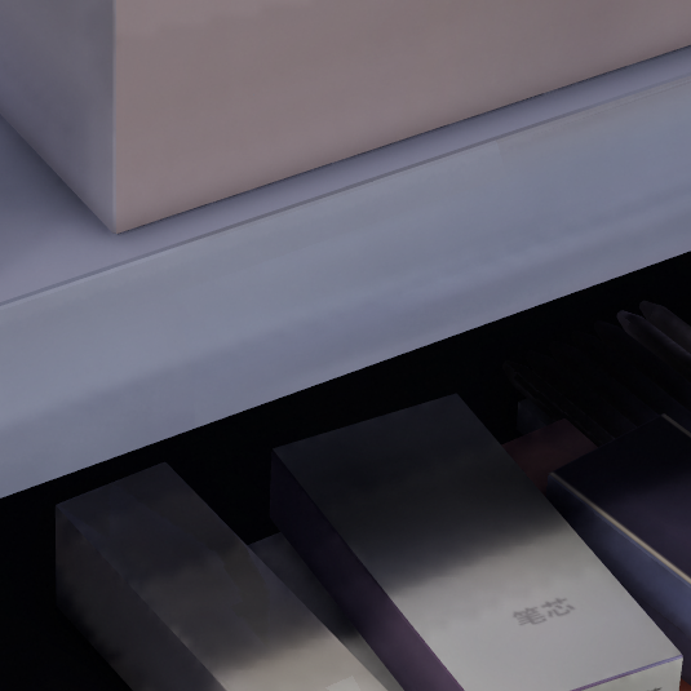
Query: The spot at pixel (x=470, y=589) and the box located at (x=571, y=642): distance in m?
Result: 0.04 meters.
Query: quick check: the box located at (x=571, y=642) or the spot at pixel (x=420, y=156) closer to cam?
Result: The spot at pixel (x=420, y=156).
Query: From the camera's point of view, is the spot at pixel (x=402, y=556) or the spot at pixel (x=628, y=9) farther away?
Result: The spot at pixel (x=402, y=556).
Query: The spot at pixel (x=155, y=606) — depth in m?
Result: 1.25 meters.
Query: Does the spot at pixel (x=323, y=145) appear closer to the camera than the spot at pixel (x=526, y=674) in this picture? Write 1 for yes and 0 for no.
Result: 1
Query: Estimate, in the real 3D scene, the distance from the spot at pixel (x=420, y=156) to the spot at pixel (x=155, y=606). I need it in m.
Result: 0.28 meters.
